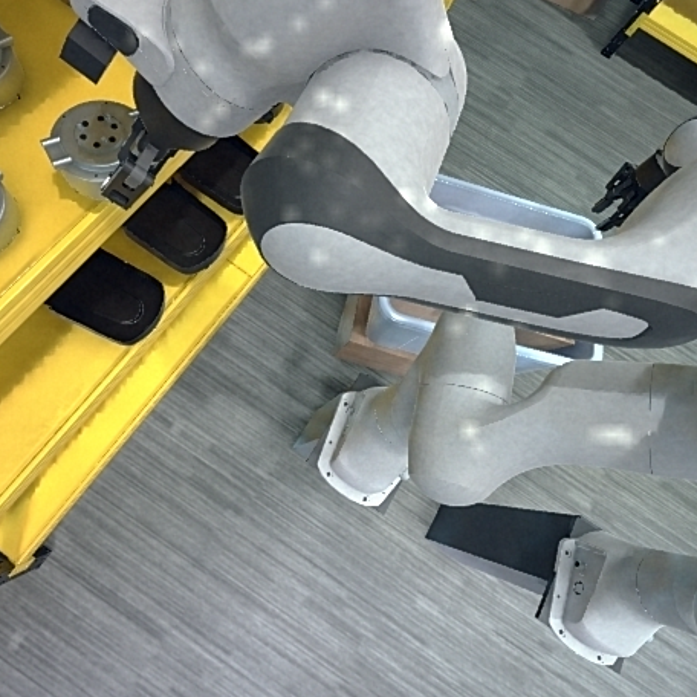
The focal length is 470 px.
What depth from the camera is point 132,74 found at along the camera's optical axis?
0.530m

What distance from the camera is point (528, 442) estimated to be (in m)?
0.511

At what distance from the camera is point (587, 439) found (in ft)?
1.584

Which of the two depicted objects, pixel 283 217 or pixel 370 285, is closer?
pixel 283 217

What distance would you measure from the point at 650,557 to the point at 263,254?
0.865 metres

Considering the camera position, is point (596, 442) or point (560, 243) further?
point (596, 442)

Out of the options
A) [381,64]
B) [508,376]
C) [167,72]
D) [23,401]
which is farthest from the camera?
[23,401]

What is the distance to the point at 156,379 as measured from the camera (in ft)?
4.029

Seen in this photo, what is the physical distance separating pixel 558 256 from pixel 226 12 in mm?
206

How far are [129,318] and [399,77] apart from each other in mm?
750

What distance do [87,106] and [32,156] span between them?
0.379ft

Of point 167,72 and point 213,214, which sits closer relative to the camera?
point 167,72

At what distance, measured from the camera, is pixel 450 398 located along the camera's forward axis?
1.826 feet

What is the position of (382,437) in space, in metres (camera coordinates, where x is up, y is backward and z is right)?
(-0.144, -0.778, 0.053)

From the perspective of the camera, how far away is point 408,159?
236 mm

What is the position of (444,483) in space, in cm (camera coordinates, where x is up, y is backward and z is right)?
(-14.8, -53.6, 10.3)

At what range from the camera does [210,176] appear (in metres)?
0.958

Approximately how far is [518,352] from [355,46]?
3.326 ft

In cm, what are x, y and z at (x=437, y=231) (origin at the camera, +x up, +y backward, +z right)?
(5.8, -23.0, 4.3)

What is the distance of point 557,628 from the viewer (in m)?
0.896

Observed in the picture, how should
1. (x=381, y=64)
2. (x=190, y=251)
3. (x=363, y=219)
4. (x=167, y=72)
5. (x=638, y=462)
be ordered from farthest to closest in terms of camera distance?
(x=190, y=251)
(x=638, y=462)
(x=167, y=72)
(x=381, y=64)
(x=363, y=219)

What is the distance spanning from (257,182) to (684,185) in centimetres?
22.7

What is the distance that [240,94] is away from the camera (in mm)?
273
